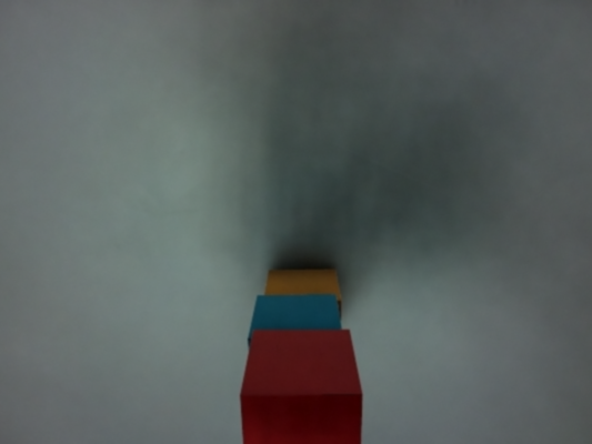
How far from the camera would you say the spot at pixel (438, 319) is (m)? Roughly is fine.
Answer:
0.27 m.
Kindly provide the distance between the spot at pixel (438, 319) and the spot at pixel (558, 384). Answer in m. Roughly is fine.
Answer:
0.09 m.
Between the spot at pixel (2, 191) and the spot at pixel (258, 355), how far is it (m)? Roughly is fine.
Answer:
0.19 m.
